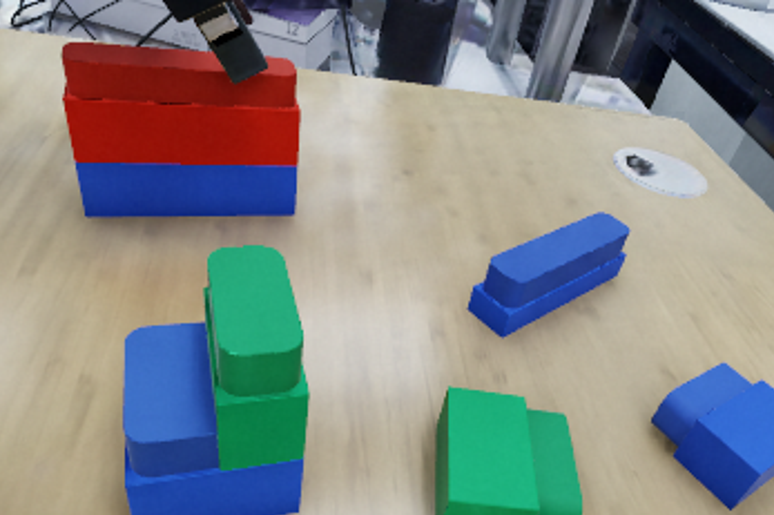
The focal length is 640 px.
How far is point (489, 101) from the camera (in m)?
0.67
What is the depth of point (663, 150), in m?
0.67
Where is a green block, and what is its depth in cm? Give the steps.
Position in the image: (509, 464)
Endpoints: (435, 467), (574, 467)
Size in pixels = 574 - 435 = 139 px
Actual size ~ 6.2 cm
Depth = focal length * actual size / size in pixels = 640 * 6.2 / 139 = 28.5 cm
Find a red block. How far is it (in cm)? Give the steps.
Position in the image: (141, 94)
Endpoints: (178, 164), (181, 49)
Size in pixels = sqrt((181 - 178)**2 + (164 - 49)**2) = 115 px
Actual size ~ 6.5 cm
Depth = focal length * actual size / size in pixels = 640 * 6.5 / 115 = 36.2 cm
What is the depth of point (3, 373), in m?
0.30
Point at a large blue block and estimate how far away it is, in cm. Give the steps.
Position in the image: (186, 199)
Endpoints: (187, 164), (187, 216)
Size in pixels = 216 - 164 = 52 px
Actual size ~ 3.5 cm
Depth = focal length * actual size / size in pixels = 640 * 3.5 / 52 = 43.1 cm
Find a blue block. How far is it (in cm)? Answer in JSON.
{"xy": [730, 453], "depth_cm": 31.4}
